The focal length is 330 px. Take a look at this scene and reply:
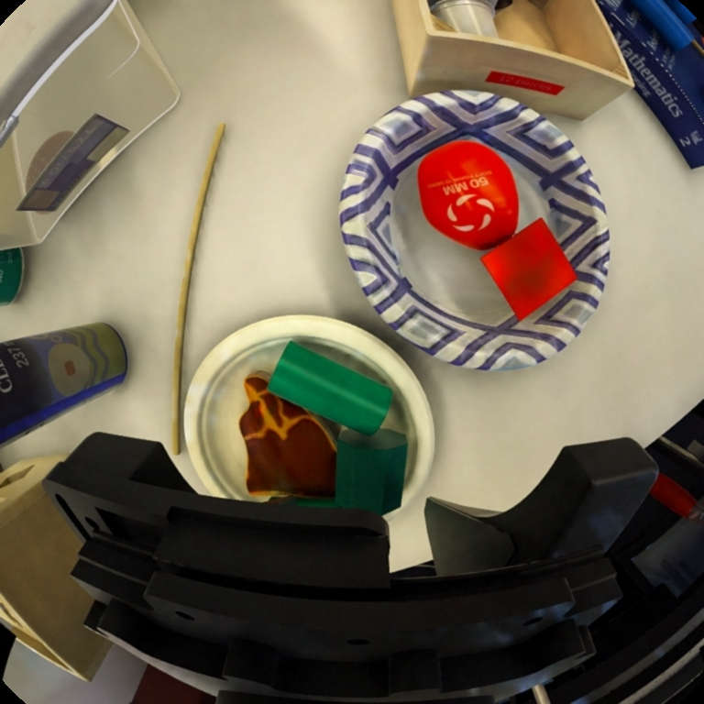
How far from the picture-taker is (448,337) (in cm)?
15.3

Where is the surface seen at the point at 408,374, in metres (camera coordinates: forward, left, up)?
(0.173, -0.030, -0.012)

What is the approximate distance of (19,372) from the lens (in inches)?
3.87

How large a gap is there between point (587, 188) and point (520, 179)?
0.04 m

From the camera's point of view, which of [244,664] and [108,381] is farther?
[108,381]

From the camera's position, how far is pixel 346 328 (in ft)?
0.55

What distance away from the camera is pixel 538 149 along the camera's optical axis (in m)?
0.14

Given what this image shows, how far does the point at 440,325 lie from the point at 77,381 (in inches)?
7.86

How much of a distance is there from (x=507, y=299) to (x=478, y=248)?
0.03 m

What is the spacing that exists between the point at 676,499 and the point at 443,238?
0.33 metres

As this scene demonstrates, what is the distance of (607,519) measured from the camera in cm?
4.4

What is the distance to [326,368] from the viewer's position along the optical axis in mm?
162

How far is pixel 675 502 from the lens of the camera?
0.19 m

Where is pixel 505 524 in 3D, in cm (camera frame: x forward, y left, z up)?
(6.7, -3.8, -4.2)

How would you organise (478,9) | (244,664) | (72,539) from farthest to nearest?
(72,539) > (478,9) > (244,664)

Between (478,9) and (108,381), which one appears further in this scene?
(108,381)

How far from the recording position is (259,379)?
179 millimetres
